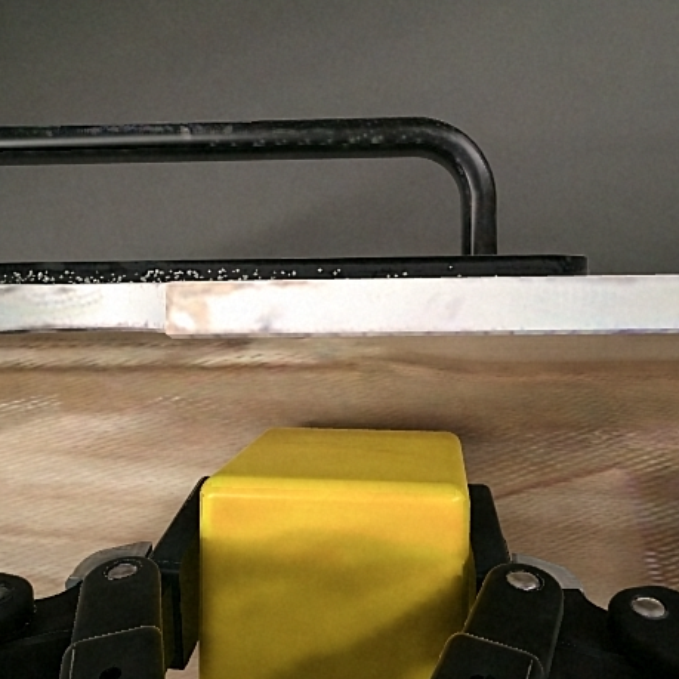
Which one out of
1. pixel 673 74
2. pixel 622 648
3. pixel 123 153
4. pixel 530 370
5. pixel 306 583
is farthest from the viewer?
pixel 673 74

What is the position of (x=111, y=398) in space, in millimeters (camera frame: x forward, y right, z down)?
(189, -61, 15)

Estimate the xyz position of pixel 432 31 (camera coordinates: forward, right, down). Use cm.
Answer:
(29.1, 4.1, -13.6)

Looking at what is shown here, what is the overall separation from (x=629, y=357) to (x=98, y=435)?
142 millimetres

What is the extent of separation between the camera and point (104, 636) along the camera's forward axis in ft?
0.307

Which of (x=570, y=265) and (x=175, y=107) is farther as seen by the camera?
(x=175, y=107)

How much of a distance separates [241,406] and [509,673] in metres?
0.113

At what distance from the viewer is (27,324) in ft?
0.439

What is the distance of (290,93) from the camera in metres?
0.300

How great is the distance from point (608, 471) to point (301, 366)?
8.5 cm

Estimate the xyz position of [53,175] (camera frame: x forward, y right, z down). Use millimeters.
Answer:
(314, -128, -75)

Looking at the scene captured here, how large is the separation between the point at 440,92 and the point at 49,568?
0.232m

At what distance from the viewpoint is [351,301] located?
0.361 ft

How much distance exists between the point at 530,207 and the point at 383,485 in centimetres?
20.2

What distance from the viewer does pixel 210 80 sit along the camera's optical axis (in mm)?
303

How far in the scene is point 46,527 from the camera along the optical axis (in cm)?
19.3

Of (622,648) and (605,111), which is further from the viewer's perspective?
(605,111)

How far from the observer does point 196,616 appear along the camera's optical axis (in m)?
0.135

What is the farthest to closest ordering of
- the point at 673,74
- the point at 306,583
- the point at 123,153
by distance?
the point at 673,74, the point at 123,153, the point at 306,583

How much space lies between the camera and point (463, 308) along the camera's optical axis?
4.25 inches

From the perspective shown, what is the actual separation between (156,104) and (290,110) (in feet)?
0.199

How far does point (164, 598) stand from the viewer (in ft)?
0.396

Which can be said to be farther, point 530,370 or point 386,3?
point 386,3
